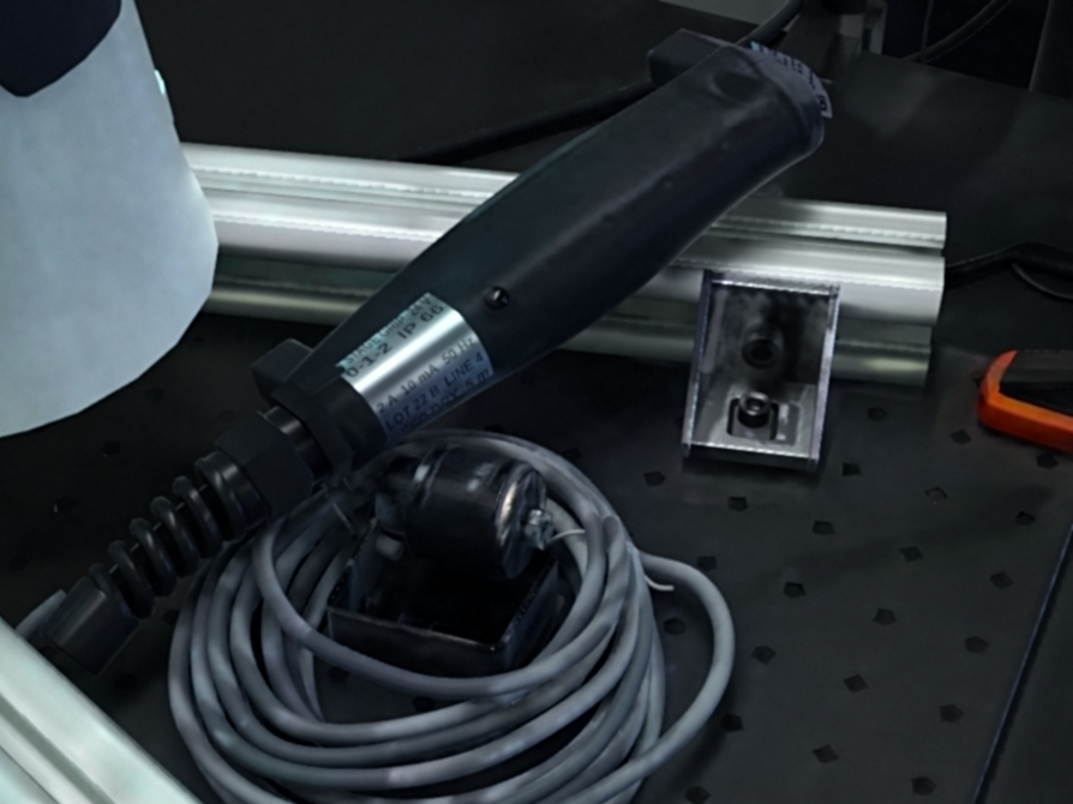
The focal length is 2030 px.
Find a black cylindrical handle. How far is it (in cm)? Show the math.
Pixel: (675, 138)
Endpoints: (48, 641), (788, 56)
Span in the image = sqrt((788 - 48)^2 + (641 - 56)^2) = 943 px
True span: about 26.6 cm
Distance = focal length * true span / span in the image = 2030 * 26.6 / 943 = 57.3 cm
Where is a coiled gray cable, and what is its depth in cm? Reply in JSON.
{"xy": [227, 661], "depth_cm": 51.6}
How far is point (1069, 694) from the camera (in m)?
0.543
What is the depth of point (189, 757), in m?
0.524
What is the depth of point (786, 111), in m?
0.572
